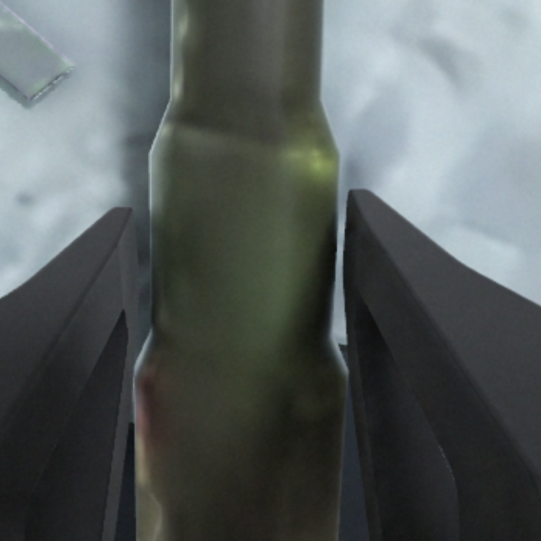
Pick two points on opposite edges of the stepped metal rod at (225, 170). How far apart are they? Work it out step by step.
Physical size: about 2.5 cm
Edge pixels: (150, 170), (341, 170)
Size in the image = 341 - 150 = 191 px
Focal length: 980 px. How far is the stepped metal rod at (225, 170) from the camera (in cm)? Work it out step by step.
Depth = focal length * physical size / size in the image = 980 * 2.5 / 191 = 12.8 cm
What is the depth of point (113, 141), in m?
0.160
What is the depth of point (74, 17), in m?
0.157
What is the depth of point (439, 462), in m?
0.112
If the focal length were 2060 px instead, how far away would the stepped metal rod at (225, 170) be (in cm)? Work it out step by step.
Depth = focal length * physical size / size in the image = 2060 * 2.5 / 191 = 27.0 cm
